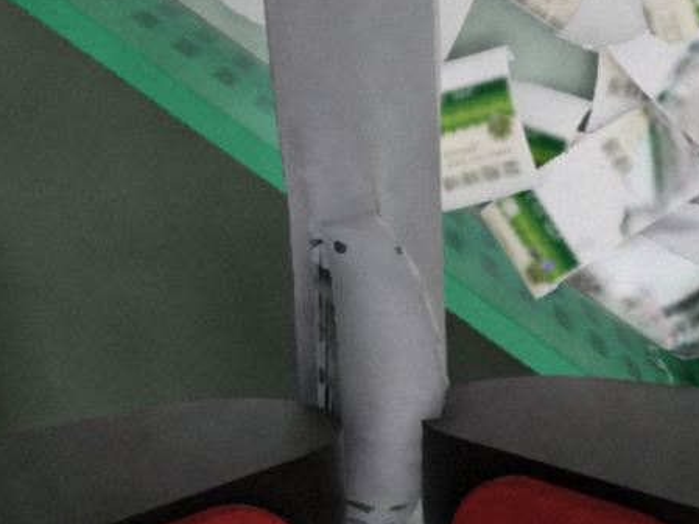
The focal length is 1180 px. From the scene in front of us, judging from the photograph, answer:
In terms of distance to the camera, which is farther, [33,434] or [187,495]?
[33,434]

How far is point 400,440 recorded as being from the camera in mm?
112

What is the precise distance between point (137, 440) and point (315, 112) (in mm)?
38

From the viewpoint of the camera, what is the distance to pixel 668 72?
21.71 inches

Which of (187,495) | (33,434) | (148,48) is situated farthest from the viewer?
(148,48)

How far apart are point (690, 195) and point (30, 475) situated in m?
0.51

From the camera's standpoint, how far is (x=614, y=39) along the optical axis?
55.8 centimetres

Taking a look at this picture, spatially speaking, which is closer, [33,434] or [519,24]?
[33,434]

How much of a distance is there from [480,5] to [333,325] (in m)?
0.49

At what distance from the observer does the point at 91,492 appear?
97 mm

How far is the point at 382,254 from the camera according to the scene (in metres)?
0.12

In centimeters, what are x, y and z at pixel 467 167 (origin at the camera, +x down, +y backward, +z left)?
(-4.5, -56.4, -5.7)

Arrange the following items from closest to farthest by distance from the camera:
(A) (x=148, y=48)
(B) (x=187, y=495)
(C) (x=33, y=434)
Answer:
1. (B) (x=187, y=495)
2. (C) (x=33, y=434)
3. (A) (x=148, y=48)

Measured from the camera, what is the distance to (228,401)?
0.402ft

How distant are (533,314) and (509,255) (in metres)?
0.03

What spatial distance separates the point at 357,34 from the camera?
0.13 m

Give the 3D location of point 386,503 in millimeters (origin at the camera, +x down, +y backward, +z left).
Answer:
(24, -116, -4)

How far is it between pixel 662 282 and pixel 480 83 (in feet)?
0.51

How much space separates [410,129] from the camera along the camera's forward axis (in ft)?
0.49

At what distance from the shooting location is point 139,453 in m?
0.11

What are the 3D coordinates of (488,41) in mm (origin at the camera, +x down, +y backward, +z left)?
(-110, -591, -69)
